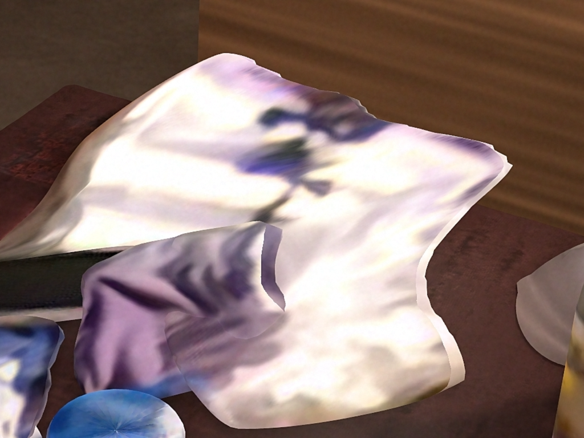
dist the white rag at [283, 168] to the purple rag at [243, 296]:
0.19 meters
estimated depth of point [165, 381]:
1.05 meters
point [404, 231] to point [56, 260] straight line:
0.26 meters
the purple rag at [243, 296] distance from lens:
1.05 meters
the white rag at [283, 168] depth:
1.22 meters
estimated depth of point [162, 161]:
1.23 meters
point [308, 363] distance from lens:
1.03 meters
camera proximity point [172, 155] vs point [247, 274]:
Point [247, 274]
